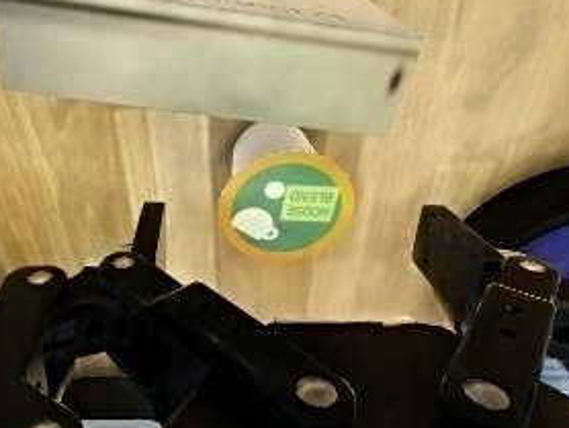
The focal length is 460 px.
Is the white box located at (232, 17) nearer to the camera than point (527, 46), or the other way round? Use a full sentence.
Out of point (527, 46) and the white box located at (232, 17), closest to the camera is the white box located at (232, 17).
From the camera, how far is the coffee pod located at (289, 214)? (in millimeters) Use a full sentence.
Seen from the camera, the coffee pod located at (289, 214) lies at a depth of 180 millimeters.
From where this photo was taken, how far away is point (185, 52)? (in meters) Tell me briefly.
Point (185, 52) sits 0.09 meters from the camera.
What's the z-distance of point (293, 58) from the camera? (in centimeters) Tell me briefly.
Point (293, 58) appears at a camera distance of 9 centimeters.
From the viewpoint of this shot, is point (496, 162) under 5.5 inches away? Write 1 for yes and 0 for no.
0
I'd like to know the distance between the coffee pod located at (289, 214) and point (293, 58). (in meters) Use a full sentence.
From the coffee pod located at (289, 214) to point (293, 58) it is 0.09 meters.
